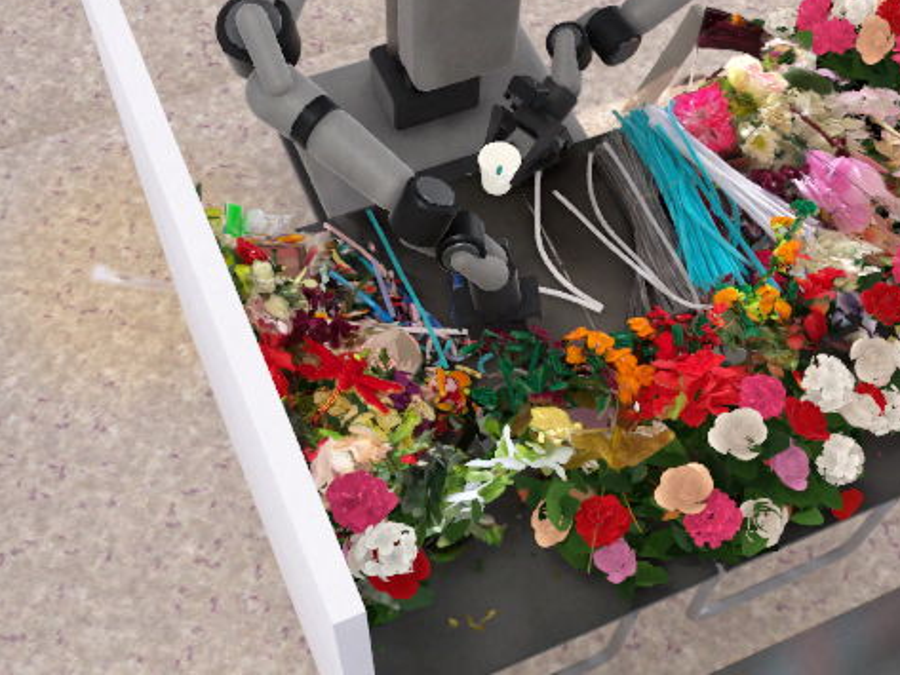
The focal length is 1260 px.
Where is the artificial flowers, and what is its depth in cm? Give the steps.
Position in the image: (697, 466)
Edge pixels: (531, 518), (884, 399)
Apparent size = √((884 - 531)² + (518 - 399)²) = 373 px
Real size ≈ 42.4 cm
Depth = focal length · real size / apparent size = 1260 · 42.4 / 373 = 143.2 cm
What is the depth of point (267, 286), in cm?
138.1
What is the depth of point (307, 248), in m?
1.610
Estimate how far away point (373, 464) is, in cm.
129.4
